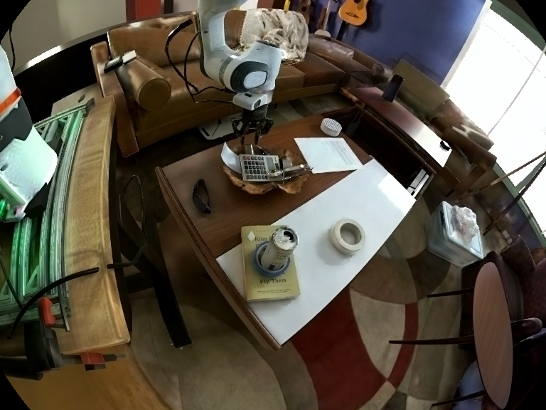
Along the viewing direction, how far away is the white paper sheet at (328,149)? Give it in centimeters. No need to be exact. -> 96 centimeters.
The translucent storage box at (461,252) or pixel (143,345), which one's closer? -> Pixel (143,345).
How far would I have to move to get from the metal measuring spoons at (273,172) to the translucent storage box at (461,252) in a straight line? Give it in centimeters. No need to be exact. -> 141 centimeters.
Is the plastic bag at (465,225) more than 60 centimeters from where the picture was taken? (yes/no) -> Yes.
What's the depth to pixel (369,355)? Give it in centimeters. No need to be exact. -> 83 centimeters.
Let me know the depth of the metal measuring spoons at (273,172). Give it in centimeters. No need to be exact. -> 73 centimeters.
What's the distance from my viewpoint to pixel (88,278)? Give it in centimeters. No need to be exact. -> 21 centimeters.
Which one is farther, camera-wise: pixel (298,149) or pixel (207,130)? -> Pixel (207,130).
